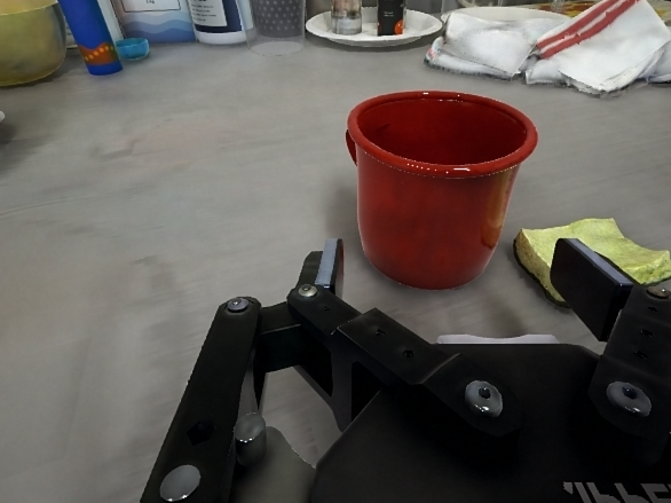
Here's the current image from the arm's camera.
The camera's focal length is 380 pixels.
### What side-to-side motion aligns the claw with the white towel near (468, 44)?
94 mm right

### The red mug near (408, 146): how do the jaws need to move on all three axes to get there?
8 mm left, 27 mm up, 84 mm forward

### The spot at (479, 126) is on the left or the right of the end effector?
right

### In image terms, is the spot at (527, 206) left of the end effector? (yes/no)
no

### Along the approach vector, what's the offset from the TCP to the white towel near (468, 44)?
371 mm

### Tell me the along-axis distance from the gripper's tips to the spot at (479, 126).
69 mm

